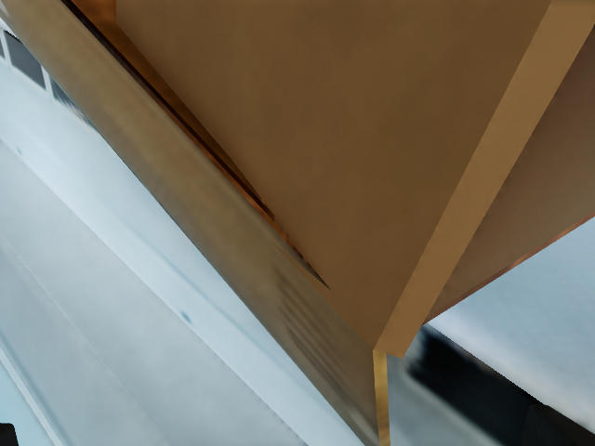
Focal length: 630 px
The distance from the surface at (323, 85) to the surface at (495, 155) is 3 cm.
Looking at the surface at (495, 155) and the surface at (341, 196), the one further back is the surface at (341, 196).
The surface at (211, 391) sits 23 cm from the camera.
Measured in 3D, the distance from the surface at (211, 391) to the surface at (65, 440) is 6 cm.
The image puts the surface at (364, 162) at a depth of 8 cm.
